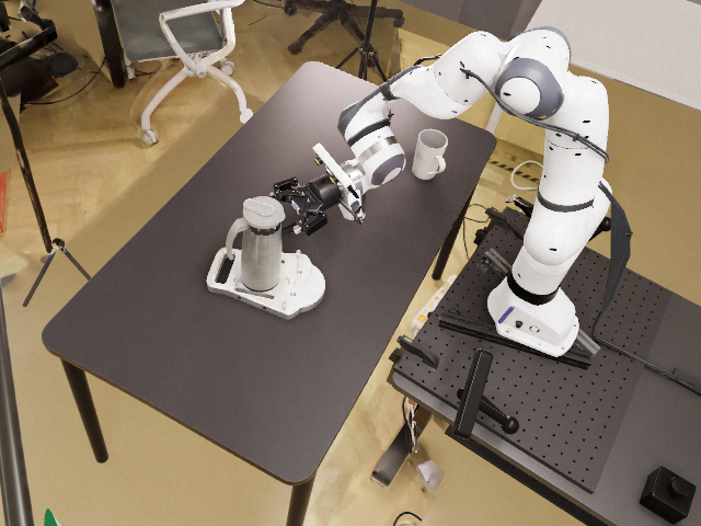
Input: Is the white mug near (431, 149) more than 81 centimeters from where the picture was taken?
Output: Yes.
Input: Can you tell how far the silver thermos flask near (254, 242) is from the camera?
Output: 144 centimeters.
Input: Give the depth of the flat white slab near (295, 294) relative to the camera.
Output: 158 centimeters.
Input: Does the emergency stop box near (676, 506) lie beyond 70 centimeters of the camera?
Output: Yes.
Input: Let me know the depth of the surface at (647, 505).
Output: 139 centimeters.
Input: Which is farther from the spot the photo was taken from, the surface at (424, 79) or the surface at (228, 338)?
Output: The surface at (228, 338).
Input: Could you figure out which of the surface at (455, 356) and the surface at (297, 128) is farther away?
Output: The surface at (297, 128).
